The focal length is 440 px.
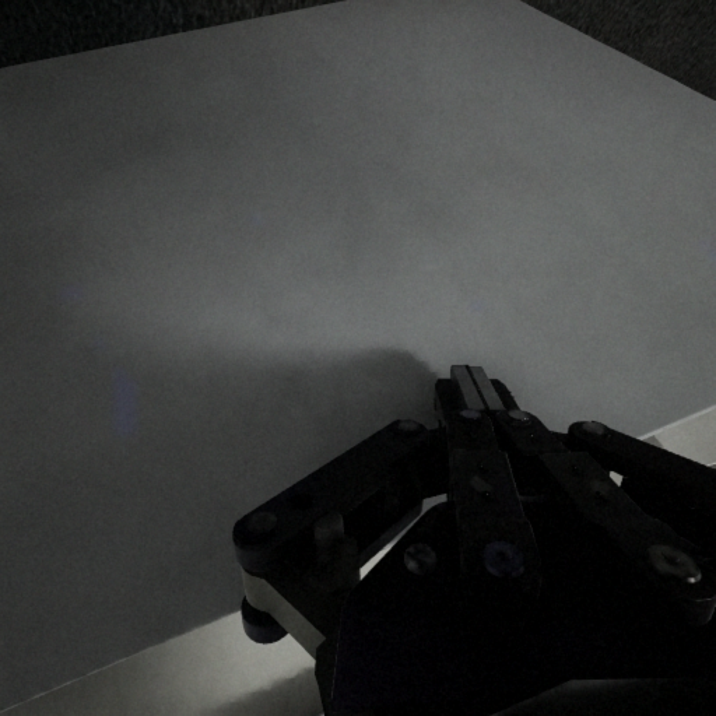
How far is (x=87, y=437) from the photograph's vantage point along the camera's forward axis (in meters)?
0.174

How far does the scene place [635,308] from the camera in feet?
0.647

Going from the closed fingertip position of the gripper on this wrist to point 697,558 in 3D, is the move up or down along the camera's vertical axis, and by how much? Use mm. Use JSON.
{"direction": "down", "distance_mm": 19}

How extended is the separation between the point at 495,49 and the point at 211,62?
245 mm

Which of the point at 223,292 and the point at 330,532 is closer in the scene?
the point at 330,532

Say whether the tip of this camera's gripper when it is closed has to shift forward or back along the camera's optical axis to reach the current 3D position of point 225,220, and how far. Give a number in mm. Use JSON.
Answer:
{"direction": "forward", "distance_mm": 83}

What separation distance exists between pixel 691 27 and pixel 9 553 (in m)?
1.164

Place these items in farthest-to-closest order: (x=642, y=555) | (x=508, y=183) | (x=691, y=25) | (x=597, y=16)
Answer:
(x=691, y=25) → (x=597, y=16) → (x=508, y=183) → (x=642, y=555)

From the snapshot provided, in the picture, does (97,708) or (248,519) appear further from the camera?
(97,708)

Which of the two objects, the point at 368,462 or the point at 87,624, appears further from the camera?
the point at 87,624

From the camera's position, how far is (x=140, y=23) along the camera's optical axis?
0.514 metres

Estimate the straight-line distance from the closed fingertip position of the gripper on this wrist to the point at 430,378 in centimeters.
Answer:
1.7

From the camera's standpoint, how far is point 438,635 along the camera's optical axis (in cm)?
6.4

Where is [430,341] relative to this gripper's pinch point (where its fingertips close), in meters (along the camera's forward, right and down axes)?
(0.024, -0.009, -0.019)

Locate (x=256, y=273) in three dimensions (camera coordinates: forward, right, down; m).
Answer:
(0.224, -0.052, -0.043)

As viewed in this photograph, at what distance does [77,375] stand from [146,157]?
0.587ft

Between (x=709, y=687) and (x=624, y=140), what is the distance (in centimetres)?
32.3

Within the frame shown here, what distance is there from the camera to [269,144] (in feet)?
0.978

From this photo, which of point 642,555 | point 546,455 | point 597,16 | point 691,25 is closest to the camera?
point 642,555

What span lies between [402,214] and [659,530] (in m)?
0.206

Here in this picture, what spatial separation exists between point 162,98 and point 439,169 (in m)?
0.238

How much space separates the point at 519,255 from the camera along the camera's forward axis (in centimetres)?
22.2

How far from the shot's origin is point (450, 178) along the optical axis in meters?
0.264

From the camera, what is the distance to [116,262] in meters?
0.236

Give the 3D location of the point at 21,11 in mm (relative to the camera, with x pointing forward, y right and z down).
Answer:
(472, -362, -373)

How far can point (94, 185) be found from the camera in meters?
0.281

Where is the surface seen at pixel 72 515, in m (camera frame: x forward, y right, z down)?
(0.156, -0.102, 0.056)
